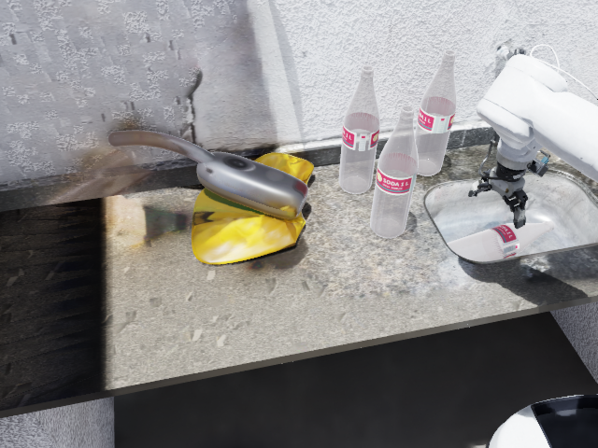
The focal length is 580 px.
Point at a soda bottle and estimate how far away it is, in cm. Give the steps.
Pixel: (429, 152)
Endpoints: (421, 175), (452, 50)
Apparent size = sqrt((452 - 421)**2 + (175 - 50)**2) = 129 px
Real size ~ 31.6 cm
Depth = focal length * real size / apparent size = 580 * 31.6 / 129 = 142.1 cm
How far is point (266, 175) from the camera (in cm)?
130.3
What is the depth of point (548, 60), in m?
1.44
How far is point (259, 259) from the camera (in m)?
1.26
